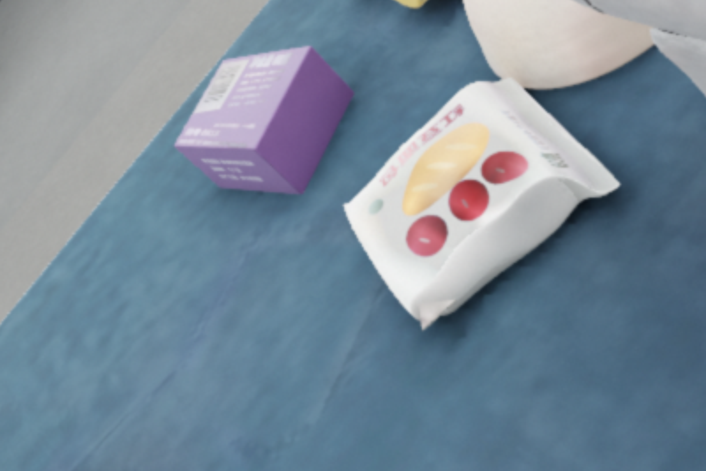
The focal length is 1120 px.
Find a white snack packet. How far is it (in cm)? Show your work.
Location: (435, 226)
Edges: (374, 263), (559, 123)
Size in pixels = sqrt((559 - 374)**2 + (263 - 123)**2) = 232 px
Real size ~ 9.4 cm
Depth = focal length * real size / size in pixels = 1120 * 9.4 / 232 = 45.4 cm
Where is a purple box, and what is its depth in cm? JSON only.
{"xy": [304, 101], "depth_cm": 56.6}
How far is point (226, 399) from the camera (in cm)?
50.2
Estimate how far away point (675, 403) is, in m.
0.361
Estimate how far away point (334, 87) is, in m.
0.581
